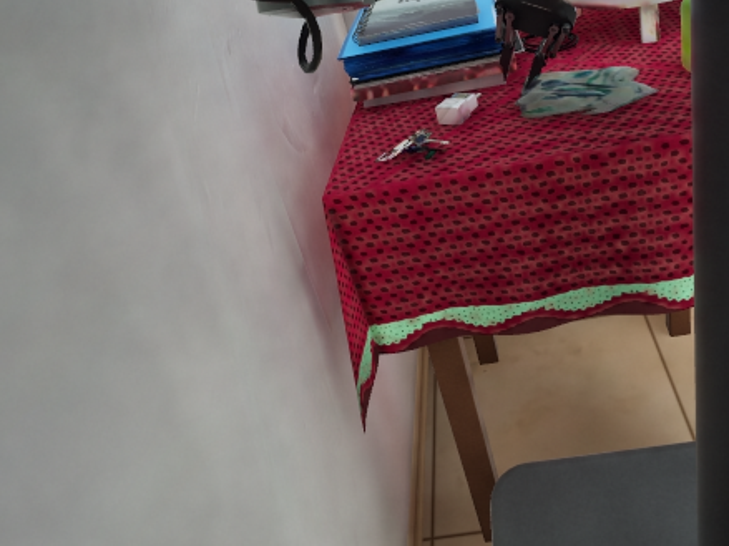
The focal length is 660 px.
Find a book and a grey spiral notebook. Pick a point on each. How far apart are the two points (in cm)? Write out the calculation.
Book: pixel (425, 83), depth ≈ 88.6 cm
Grey spiral notebook: pixel (464, 9), depth ≈ 91.5 cm
Offset across the image ≈ 12.1 cm
Depth offset = 91.5 − 88.6 = 2.9 cm
Total distance = √(offset across the image² + depth offset²) = √(12.1² + 2.9²) = 12.4 cm
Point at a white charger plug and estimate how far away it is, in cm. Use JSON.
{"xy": [450, 107], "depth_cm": 80.3}
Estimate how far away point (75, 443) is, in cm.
36.0
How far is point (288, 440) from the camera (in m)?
0.658
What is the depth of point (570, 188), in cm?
71.3
